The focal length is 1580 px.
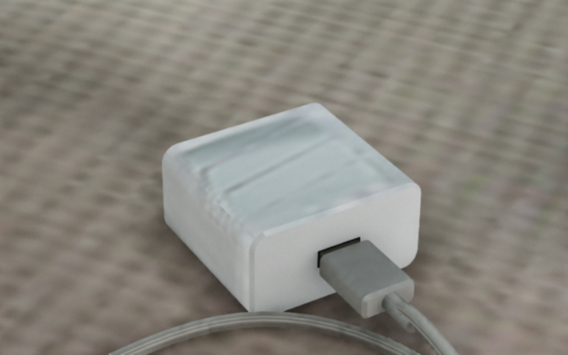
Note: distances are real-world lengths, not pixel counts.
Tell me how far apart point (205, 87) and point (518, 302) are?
14.1 centimetres

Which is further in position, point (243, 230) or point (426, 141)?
point (426, 141)

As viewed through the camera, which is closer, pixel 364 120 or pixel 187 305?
pixel 187 305

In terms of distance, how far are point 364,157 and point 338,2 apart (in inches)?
5.79

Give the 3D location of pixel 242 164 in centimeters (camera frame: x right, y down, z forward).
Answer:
(-1.1, -0.3, 41.7)

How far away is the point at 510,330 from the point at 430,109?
0.111 metres

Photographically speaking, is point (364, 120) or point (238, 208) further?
point (364, 120)

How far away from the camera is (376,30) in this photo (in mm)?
538

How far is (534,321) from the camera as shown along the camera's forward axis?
405mm

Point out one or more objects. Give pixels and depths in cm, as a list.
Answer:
- white charger block (287, 160): 41.8 cm
- white cable (194, 331): 39.7 cm
- cable plug (356, 273): 39.3 cm

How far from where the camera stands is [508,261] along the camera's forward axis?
16.79 inches

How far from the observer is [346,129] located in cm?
43.2

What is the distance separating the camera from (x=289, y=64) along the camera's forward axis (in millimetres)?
517

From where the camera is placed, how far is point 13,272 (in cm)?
42.1

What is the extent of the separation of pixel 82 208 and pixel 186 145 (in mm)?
42

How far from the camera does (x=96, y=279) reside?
1.373 feet

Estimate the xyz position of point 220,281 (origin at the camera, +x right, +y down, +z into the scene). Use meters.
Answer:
(-0.017, 0.027, 0.414)

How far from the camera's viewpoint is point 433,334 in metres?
0.374
